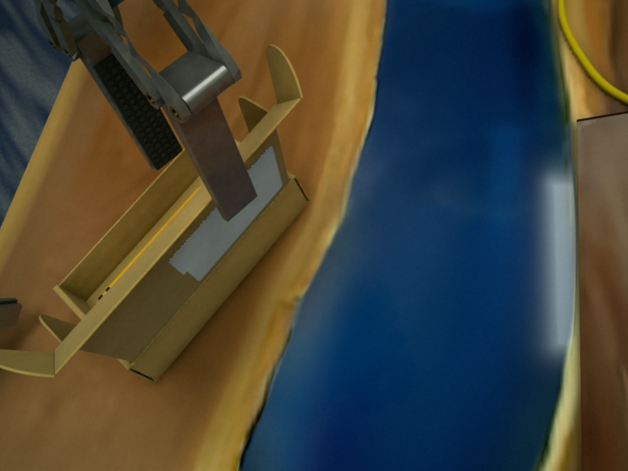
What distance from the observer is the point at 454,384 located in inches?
16.30

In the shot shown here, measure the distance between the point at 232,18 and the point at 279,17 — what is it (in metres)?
0.06

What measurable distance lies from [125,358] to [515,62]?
1.372 ft

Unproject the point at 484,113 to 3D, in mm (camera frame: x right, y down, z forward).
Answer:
(148, -106, 511)

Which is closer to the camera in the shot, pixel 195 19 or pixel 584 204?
pixel 195 19

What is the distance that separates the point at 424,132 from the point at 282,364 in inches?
9.39

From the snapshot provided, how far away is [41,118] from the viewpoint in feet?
5.96

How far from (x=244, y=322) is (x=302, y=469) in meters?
0.13

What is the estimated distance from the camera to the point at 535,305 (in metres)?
0.42

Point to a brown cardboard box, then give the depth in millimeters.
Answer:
(126, 326), 390 millimeters

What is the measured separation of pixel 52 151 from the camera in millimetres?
655

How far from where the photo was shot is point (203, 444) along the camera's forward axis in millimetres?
445

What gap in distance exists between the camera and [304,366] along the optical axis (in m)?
0.45

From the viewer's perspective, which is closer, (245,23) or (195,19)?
(195,19)

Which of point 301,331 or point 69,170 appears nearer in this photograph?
point 301,331

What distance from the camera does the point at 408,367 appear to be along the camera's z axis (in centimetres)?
42.9

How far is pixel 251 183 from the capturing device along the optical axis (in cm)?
29.8

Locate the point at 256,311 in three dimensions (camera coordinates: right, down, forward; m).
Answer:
(-0.049, 0.064, 0.485)
